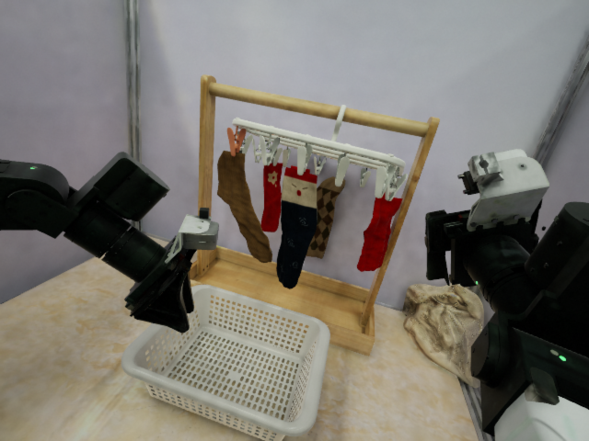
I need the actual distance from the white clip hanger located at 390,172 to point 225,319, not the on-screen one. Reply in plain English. The actual distance between the white clip hanger located at 390,172 and point 225,319 is close to 51.9 cm.
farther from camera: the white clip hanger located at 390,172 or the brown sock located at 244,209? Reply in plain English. Ranking the white clip hanger located at 390,172 and the brown sock located at 244,209 by depth, the farther comes out as the brown sock.
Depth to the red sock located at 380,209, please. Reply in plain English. The estimated depth of the red sock located at 380,209 from the camera is 59.8 cm.
